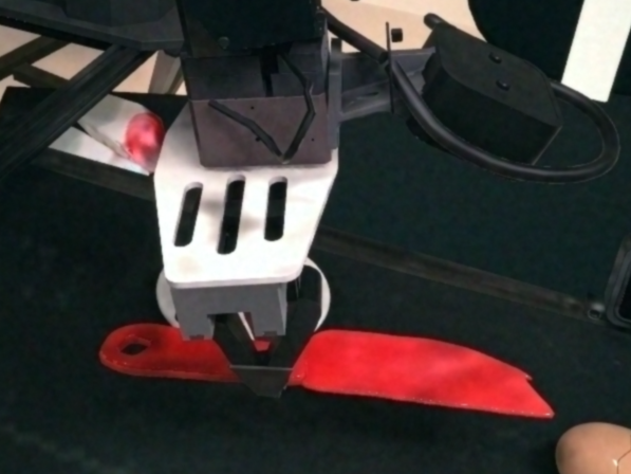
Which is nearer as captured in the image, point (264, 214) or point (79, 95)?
point (264, 214)

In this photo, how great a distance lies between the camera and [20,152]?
0.620 meters

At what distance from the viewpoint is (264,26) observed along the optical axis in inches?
11.15

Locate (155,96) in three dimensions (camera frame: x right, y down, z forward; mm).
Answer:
(-179, -157, 1025)

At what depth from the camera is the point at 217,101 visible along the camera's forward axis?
1.024ft

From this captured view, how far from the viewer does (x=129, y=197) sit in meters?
0.613

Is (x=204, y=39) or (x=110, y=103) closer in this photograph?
(x=204, y=39)

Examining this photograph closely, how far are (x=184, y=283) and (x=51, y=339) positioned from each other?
247mm

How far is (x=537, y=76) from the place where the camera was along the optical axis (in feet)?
1.091

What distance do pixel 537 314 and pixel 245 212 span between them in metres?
0.298

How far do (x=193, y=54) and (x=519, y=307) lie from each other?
1.062ft

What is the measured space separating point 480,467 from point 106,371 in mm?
199

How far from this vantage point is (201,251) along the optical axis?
0.968ft

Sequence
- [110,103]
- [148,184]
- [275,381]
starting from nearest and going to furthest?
[275,381] < [148,184] < [110,103]

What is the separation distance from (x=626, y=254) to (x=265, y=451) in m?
0.238

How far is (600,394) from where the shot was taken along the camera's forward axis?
511mm

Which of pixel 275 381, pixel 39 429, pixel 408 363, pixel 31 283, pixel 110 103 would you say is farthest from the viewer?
pixel 110 103

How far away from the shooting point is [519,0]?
133.7 centimetres

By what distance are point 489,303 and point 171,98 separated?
22.36 inches

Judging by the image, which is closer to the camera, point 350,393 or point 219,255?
point 219,255

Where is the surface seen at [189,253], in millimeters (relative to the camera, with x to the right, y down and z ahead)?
(-40, 5, 295)

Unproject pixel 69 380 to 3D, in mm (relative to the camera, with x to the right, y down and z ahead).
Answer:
(-129, 75, 482)

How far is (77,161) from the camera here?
2.107 feet
